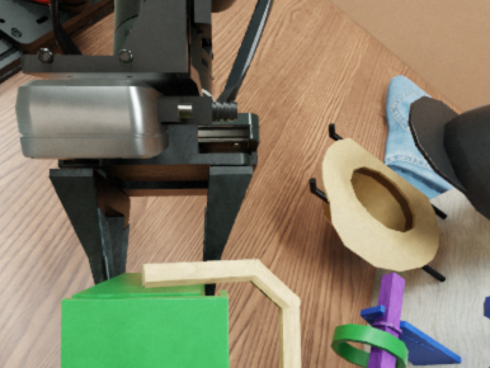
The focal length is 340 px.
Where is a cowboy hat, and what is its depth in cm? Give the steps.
Location: (354, 184)
Edge pixels: (321, 171), (434, 257)
Size in pixels = √((434 - 321)² + (257 - 171)²) = 142 px
Real size ≈ 15.8 cm
Depth = focal length × real size / size in pixels = 340 × 15.8 / 142 = 37.8 cm
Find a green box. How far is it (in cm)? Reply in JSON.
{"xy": [142, 355], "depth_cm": 11.8}
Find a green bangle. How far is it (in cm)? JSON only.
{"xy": [399, 347], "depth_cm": 27.9}
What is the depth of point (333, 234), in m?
0.476
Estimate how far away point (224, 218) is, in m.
0.161
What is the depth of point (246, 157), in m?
0.158
